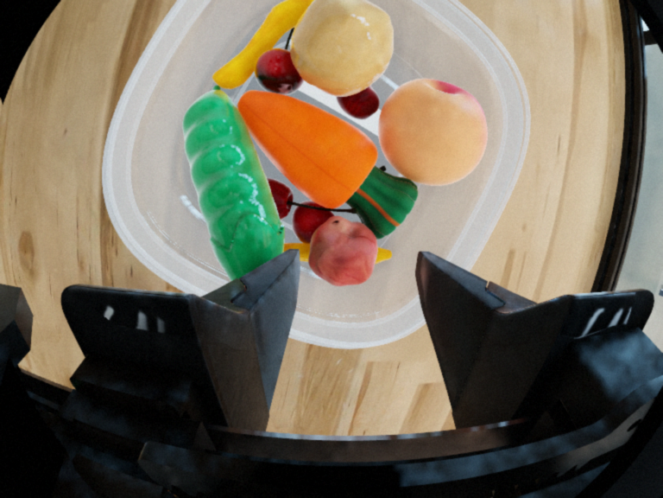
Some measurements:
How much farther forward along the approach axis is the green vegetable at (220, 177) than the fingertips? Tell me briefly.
I'd say 0.8 cm.
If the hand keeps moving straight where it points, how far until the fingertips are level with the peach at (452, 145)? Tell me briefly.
Roughly 2.4 cm.
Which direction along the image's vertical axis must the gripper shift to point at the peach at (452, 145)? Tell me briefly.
Up, in the camera frame.
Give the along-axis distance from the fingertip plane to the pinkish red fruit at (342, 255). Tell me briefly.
1.4 cm forward.
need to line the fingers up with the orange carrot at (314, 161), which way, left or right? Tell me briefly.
Hmm, left.
